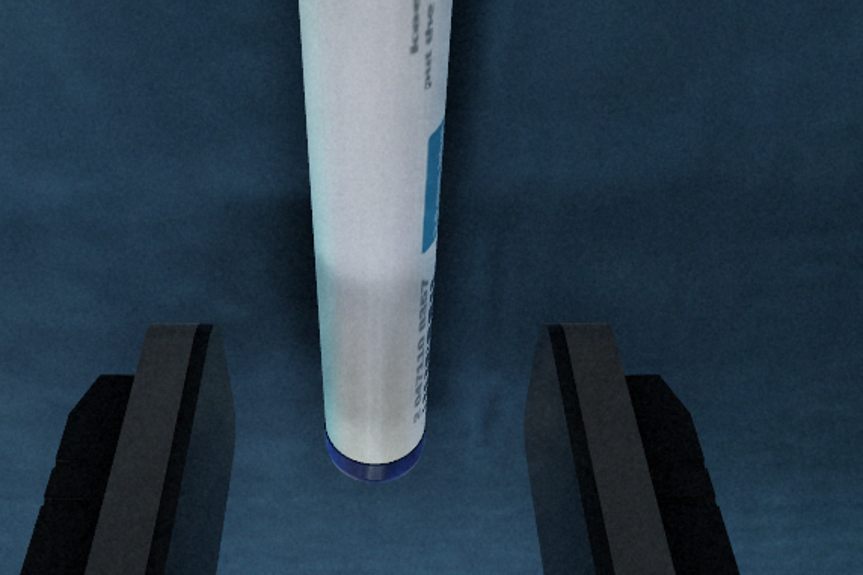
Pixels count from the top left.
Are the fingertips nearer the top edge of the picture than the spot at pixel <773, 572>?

Yes.

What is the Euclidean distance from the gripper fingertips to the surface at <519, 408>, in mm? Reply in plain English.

Straight-line range from the fingertips to the surface at <519, 408>: 46 mm.

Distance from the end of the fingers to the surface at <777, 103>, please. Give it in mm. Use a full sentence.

The surface at <777, 103> lies roughly 55 mm from the fingertips.

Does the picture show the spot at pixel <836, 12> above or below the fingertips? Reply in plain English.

The spot at pixel <836, 12> appears above the fingertips in the picture.

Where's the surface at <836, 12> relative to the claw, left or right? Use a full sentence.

Compared with the jaws, the surface at <836, 12> is off to the right.

